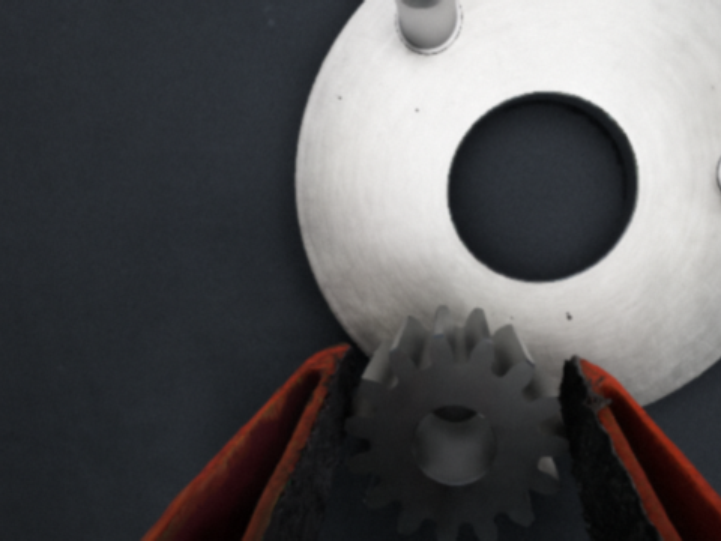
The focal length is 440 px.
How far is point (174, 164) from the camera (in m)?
0.14
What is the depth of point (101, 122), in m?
0.14
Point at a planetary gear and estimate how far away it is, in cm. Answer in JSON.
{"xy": [488, 469], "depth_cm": 8.2}
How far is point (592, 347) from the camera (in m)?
0.12
